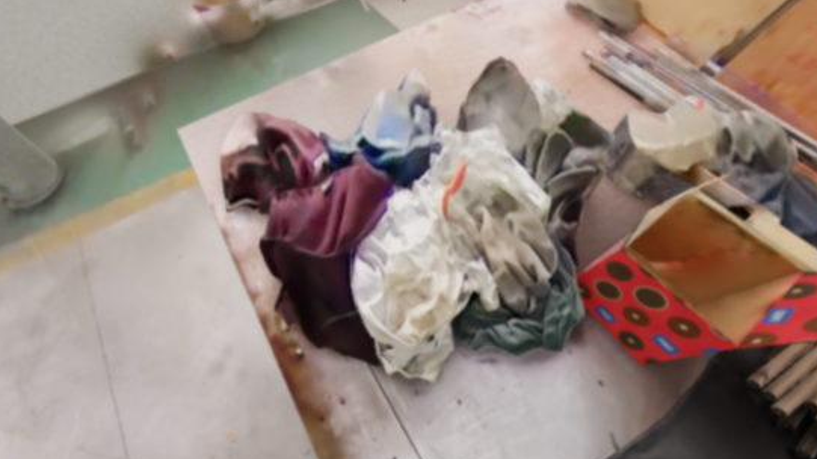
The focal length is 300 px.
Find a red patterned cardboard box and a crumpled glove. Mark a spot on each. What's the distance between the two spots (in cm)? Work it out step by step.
Red patterned cardboard box: pixel (733, 293), depth ≈ 38.2 cm
Crumpled glove: pixel (523, 252), depth ≈ 37.2 cm
Difference across the image ≈ 27.6 cm
Depth difference = 38.2 − 37.2 = 1.0 cm
Distance = √(difference across the image² + depth difference²) = √(27.6² + 1.0²) = 27.6 cm
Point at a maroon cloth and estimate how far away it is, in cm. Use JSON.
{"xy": [254, 169], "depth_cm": 49.1}
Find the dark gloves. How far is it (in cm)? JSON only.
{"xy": [568, 163], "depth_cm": 40.0}
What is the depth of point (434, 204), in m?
0.391
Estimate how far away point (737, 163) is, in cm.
45.2
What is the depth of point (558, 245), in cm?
39.4
